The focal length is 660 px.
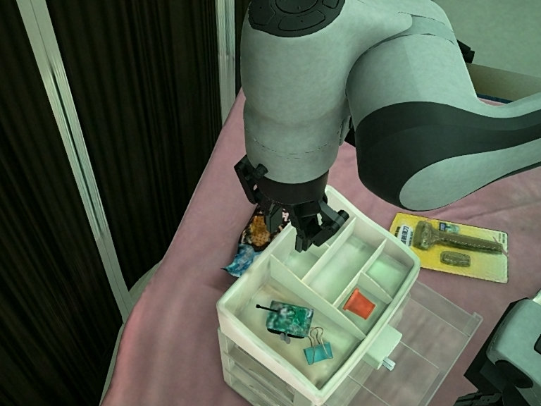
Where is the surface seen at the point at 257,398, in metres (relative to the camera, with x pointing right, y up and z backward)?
(-0.018, -0.268, -0.904)

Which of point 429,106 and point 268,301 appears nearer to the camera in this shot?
point 429,106

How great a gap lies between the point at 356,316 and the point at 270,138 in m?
0.305

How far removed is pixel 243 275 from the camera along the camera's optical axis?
2.425 feet

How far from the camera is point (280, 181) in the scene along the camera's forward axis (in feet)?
1.961

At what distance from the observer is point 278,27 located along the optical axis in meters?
0.465

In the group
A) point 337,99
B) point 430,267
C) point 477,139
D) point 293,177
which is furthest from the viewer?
point 430,267

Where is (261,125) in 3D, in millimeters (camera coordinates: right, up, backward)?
(-7, 65, -550)

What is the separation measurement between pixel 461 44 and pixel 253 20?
6.476ft

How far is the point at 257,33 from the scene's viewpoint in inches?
18.69

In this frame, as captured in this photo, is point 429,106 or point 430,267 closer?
point 429,106

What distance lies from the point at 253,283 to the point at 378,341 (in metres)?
0.168

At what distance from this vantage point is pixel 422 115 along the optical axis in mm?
453

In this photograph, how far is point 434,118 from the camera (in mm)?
450

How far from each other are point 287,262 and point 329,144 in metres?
0.273

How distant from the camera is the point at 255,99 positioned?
20.52 inches

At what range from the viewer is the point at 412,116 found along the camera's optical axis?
0.455 metres
